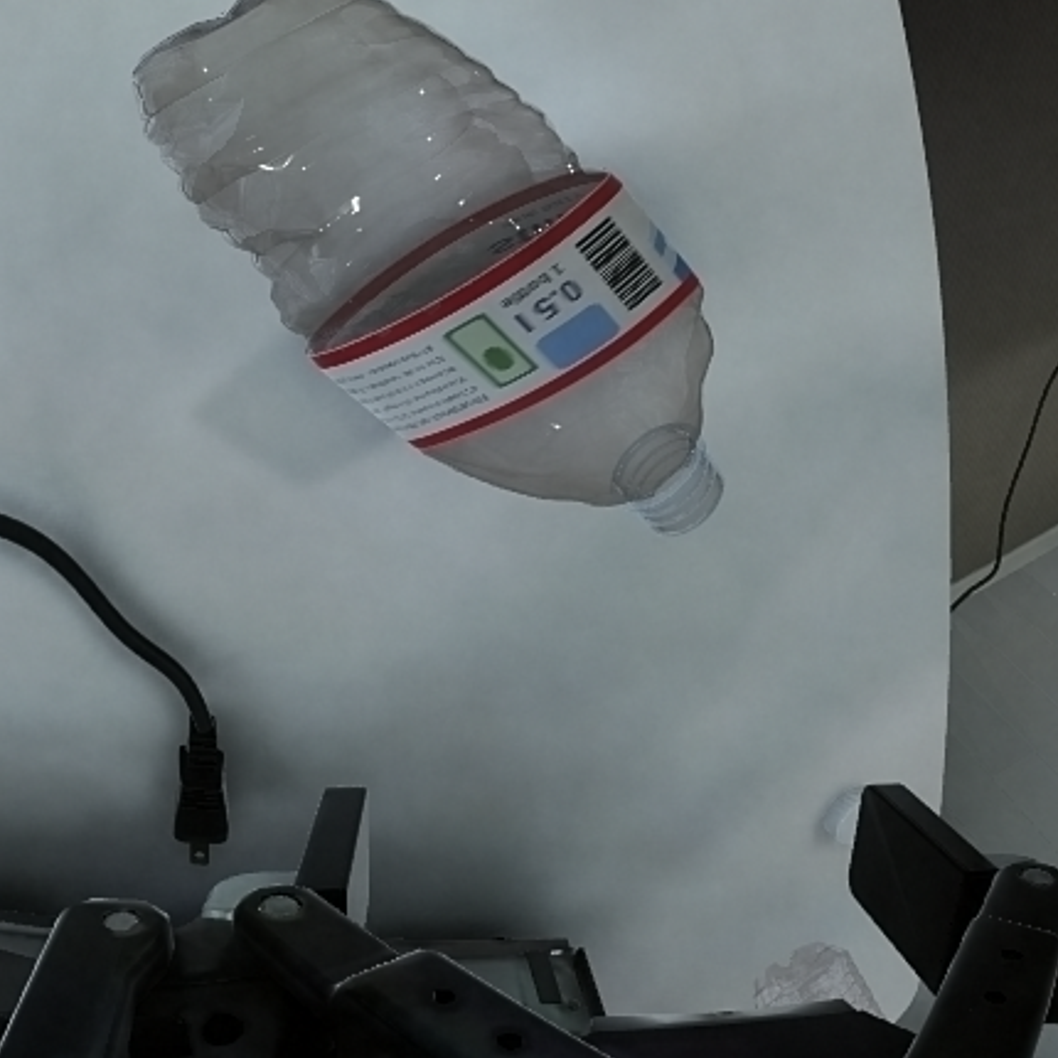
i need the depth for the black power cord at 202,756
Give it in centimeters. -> approximately 28.0 centimeters
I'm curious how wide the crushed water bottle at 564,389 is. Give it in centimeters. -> approximately 7.3 centimeters
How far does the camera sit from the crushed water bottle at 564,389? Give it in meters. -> approximately 0.211 meters
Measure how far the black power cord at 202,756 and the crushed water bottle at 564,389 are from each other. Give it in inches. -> approximately 6.4 inches
